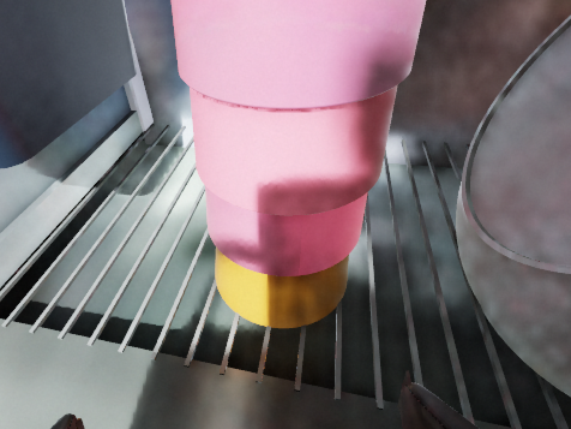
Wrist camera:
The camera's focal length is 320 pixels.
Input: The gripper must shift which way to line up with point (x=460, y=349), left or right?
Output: Right
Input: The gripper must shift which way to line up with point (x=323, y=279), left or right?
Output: Right
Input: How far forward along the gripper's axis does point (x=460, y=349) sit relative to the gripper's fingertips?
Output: 69 millimeters
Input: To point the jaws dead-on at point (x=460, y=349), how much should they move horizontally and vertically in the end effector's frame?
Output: Right 125 millimeters / down 51 millimeters
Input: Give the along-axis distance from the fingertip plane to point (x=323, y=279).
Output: 62 millimeters
